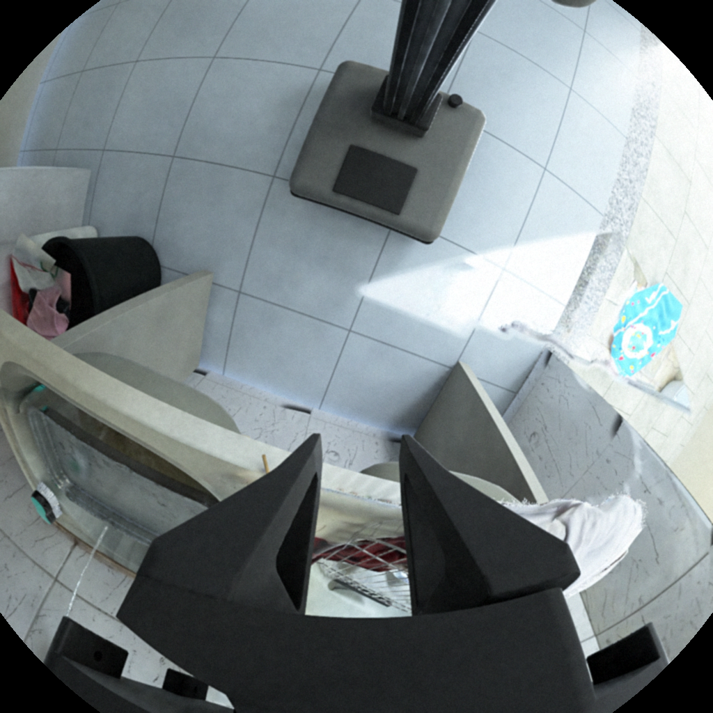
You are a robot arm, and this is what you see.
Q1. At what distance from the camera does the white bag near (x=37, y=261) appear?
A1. 21.5 in

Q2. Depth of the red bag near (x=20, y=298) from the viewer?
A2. 23.6 in

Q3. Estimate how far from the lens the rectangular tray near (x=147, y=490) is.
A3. 14.5 in

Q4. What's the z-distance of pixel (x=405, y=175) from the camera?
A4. 28.3 in

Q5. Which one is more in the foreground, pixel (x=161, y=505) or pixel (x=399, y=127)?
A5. pixel (x=161, y=505)

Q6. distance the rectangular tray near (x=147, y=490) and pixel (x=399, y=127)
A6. 38.6 in

